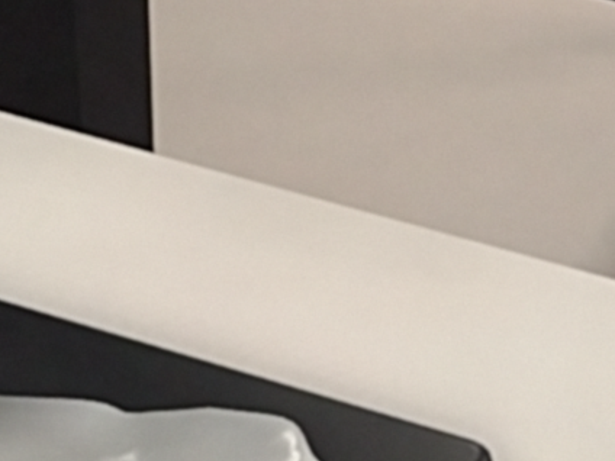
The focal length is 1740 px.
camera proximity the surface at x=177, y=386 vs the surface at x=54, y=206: The surface at x=177, y=386
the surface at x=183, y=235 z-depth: 12 inches
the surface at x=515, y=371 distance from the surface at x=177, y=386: 2 inches
